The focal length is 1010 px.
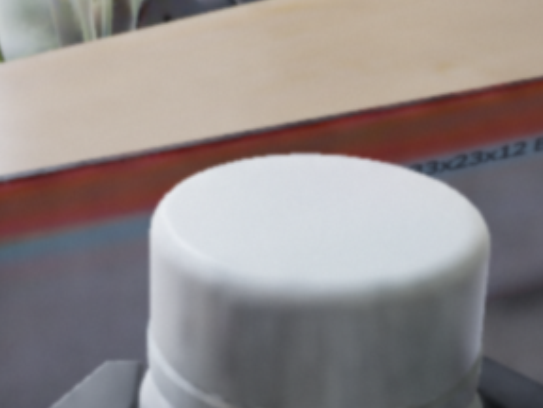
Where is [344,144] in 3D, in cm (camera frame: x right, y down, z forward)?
(1.2, -1.0, 17.2)

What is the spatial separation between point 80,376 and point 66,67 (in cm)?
14.6

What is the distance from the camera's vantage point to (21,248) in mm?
155

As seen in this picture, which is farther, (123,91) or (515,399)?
(123,91)

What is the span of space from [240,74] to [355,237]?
0.711ft

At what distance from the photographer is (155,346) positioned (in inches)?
3.54

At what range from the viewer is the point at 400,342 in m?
0.079

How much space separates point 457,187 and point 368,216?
0.104 meters

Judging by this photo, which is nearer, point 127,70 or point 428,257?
point 428,257

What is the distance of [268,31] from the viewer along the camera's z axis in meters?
0.323

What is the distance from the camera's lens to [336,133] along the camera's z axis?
0.170 metres

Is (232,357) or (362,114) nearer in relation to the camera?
(232,357)

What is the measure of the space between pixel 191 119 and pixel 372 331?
20.0 centimetres

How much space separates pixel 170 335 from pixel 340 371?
0.60 inches

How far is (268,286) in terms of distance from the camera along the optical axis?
7.7 cm

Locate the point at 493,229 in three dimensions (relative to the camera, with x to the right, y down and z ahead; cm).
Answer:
(4.2, 0.5, 19.8)

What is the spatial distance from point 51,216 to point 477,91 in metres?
0.077

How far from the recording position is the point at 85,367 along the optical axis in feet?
0.565

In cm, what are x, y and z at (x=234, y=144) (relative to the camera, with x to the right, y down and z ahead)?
(-0.6, -1.0, 16.2)

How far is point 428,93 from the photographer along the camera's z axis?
29.0 centimetres

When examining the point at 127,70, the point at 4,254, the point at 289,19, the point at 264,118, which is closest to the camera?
the point at 4,254

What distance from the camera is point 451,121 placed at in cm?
17.9

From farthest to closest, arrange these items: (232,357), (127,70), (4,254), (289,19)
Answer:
(289,19), (127,70), (4,254), (232,357)
